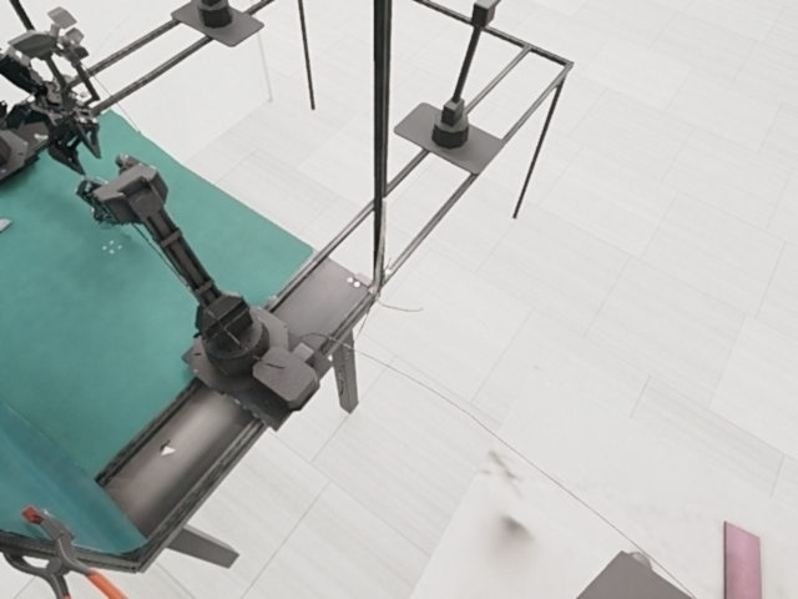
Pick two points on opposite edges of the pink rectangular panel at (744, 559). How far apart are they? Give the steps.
Physical span ≈ 7.6 cm
Opposite edges: (724, 559), (760, 559)
Span in the image = 760 - 724 = 36 px
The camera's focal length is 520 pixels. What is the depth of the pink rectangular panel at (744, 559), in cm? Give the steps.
Depth = focal length × physical span / span in the image = 520 × 7.6 / 36 = 109.8 cm
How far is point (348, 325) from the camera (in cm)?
120.4
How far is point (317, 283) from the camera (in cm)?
127.4
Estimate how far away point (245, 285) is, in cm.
126.3
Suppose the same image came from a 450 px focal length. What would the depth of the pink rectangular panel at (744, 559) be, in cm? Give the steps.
Depth = focal length × physical span / span in the image = 450 × 7.6 / 36 = 95.0 cm
